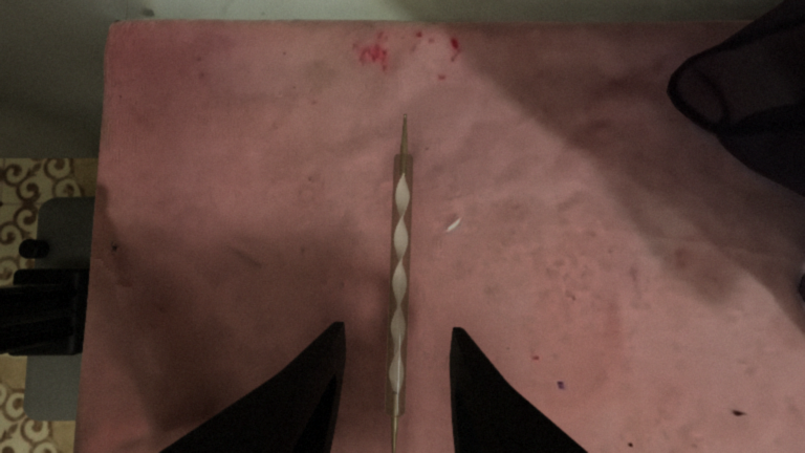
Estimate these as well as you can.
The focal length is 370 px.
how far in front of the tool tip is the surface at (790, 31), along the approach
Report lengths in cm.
about 1.8cm
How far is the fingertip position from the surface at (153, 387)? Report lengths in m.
about 0.103m
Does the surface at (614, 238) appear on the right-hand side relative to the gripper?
yes
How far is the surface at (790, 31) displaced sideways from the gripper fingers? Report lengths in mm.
95mm to the right
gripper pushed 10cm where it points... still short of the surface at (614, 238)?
no
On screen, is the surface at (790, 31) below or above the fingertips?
above
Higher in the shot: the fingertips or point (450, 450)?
the fingertips
